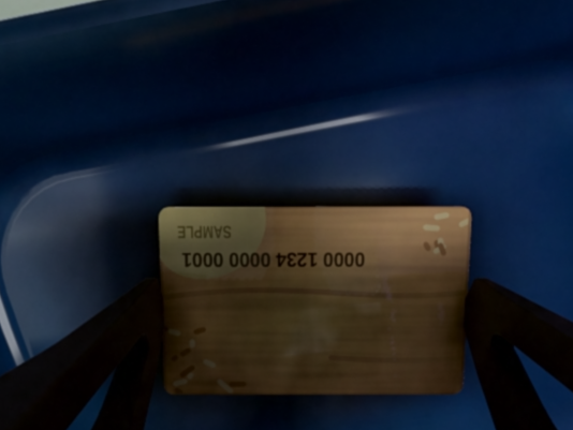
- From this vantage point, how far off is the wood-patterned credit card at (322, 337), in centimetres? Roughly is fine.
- It's about 10 centimetres away.
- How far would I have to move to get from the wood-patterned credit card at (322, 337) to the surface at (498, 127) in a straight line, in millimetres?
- I get 87 millimetres.
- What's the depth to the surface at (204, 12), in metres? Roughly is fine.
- The camera is 0.06 metres from the surface at (204, 12).
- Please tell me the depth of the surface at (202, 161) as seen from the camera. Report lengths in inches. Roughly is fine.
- It's 5 inches away.
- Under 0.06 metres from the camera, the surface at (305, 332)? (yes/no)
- No.
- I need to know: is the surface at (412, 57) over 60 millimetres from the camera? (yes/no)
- Yes.
